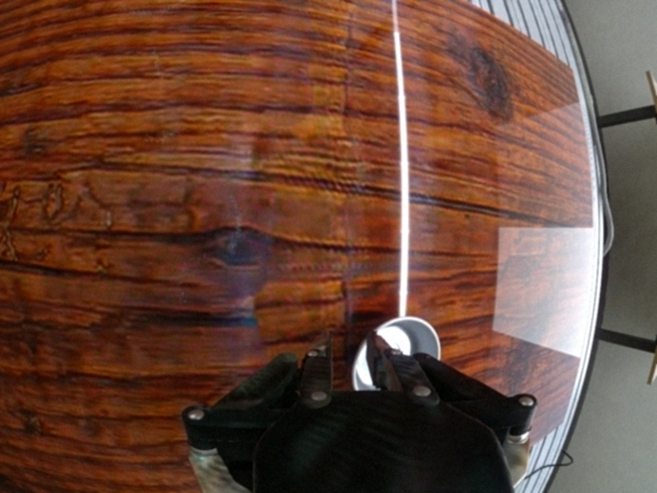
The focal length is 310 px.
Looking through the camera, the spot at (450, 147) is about 24.5 centimeters away.
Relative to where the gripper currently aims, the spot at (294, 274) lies 3.6 centimeters to the left and 4.1 centimeters up.
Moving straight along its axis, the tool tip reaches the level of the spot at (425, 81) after 7.0 centimeters.
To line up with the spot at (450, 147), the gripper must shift right.
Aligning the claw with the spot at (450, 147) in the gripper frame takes 9.3 centimeters to the right and 14.1 centimeters up.
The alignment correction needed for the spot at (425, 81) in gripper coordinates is 7.3 centimeters to the right and 20.0 centimeters up.
